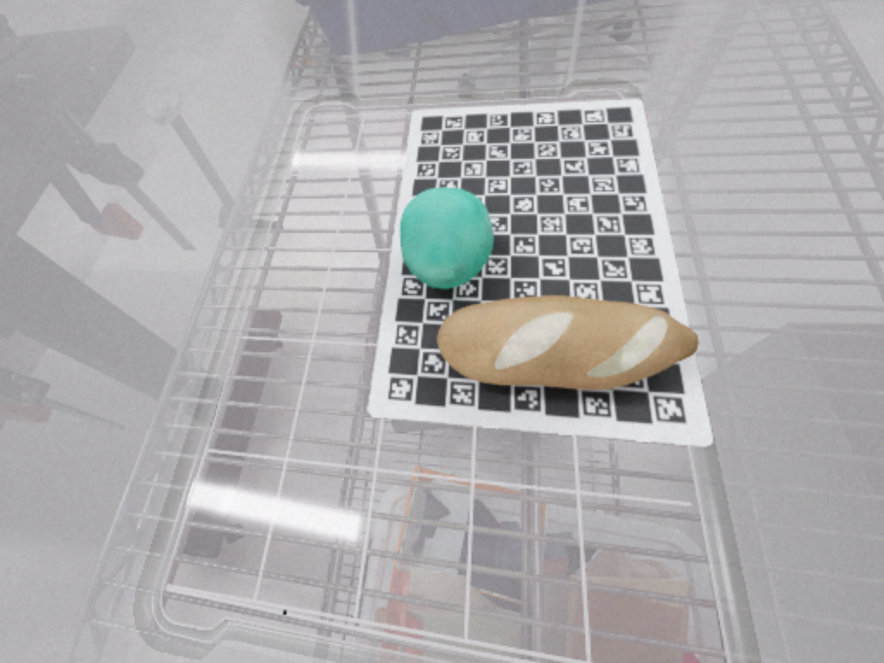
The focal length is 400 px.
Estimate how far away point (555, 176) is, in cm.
32.4
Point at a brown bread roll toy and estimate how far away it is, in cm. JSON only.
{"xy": [579, 351], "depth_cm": 20.4}
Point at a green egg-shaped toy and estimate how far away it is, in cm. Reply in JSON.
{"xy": [437, 228], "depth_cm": 24.3}
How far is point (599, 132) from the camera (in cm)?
33.8
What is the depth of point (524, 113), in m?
0.360
